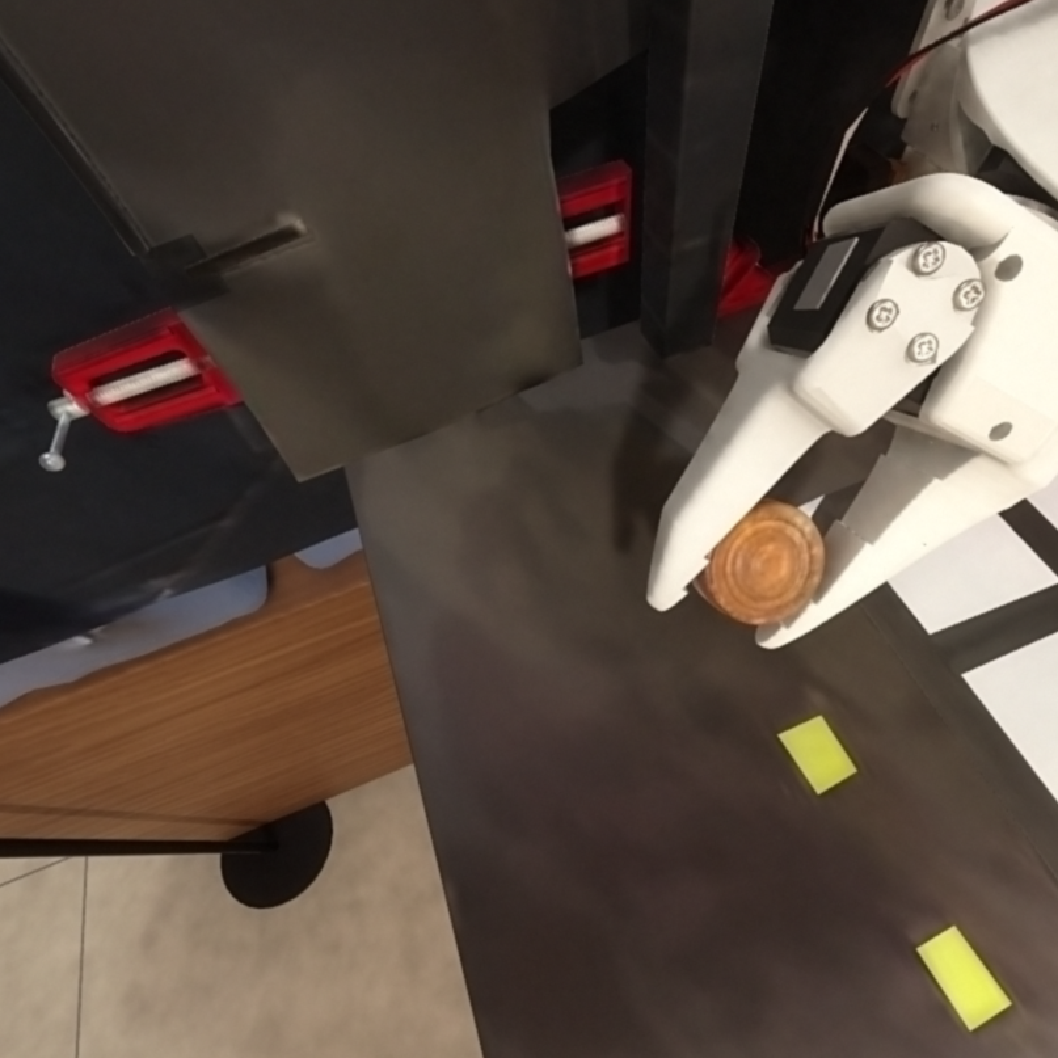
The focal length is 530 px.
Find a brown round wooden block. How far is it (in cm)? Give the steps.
Location: (749, 559)
Edges: (723, 613), (812, 520)
Apparent size = sqrt((812 - 723)**2 + (613 - 520)**2) = 129 px
Real size ~ 3.2 cm
Distance from the camera = focal length * real size / apparent size = 530 * 3.2 / 129 = 13.1 cm
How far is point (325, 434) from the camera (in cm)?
21.3
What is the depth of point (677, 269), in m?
0.203
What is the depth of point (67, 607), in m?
0.291
